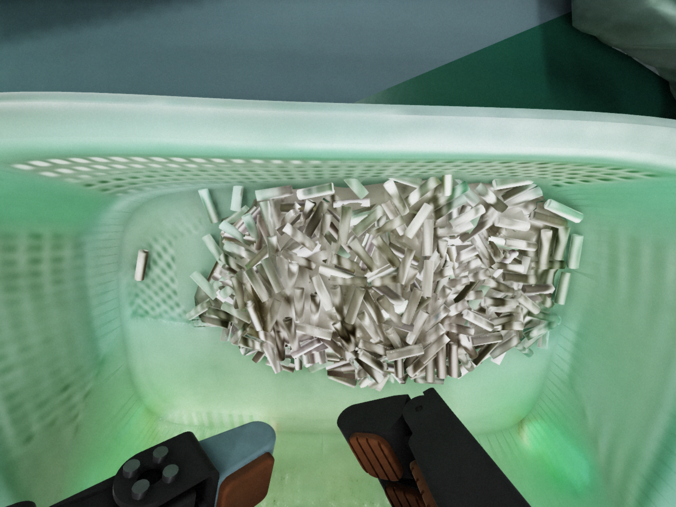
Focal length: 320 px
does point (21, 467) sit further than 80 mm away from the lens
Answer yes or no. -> Yes
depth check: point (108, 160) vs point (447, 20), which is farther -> When point (108, 160) and point (447, 20) are compared by camera distance, the farther is point (447, 20).
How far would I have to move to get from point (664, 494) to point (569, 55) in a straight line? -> Point (664, 494) and point (569, 55) are 192 mm apart.
